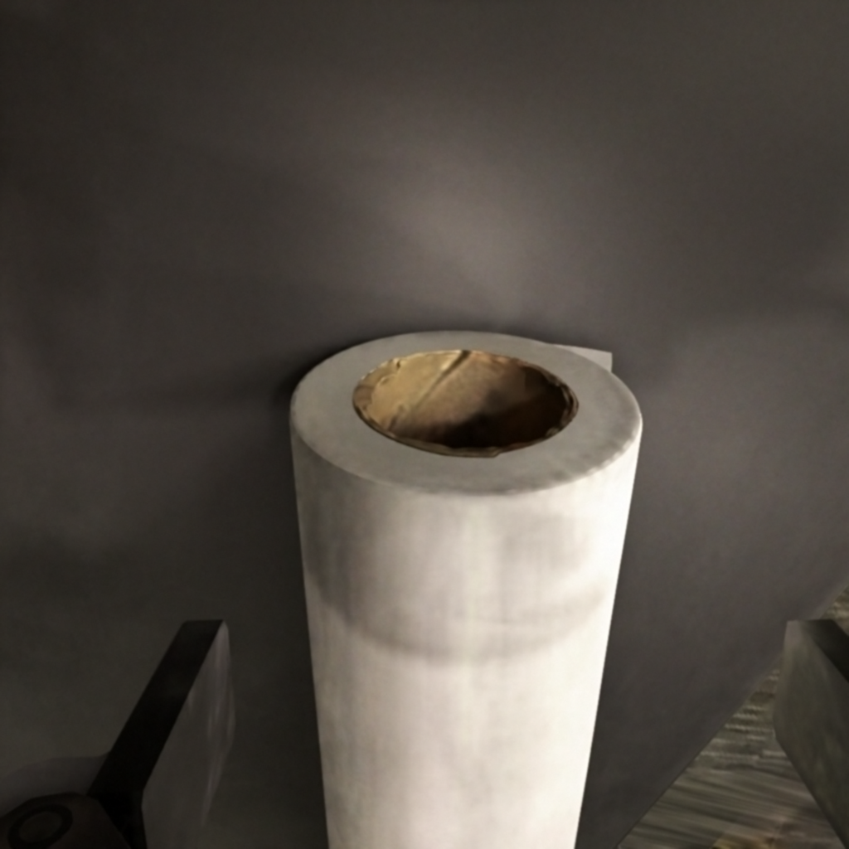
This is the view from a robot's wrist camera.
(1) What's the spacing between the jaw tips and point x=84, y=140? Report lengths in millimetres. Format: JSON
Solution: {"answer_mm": 120}
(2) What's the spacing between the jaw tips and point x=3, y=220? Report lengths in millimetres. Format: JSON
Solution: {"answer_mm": 125}
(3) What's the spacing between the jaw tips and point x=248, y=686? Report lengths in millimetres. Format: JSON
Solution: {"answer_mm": 118}
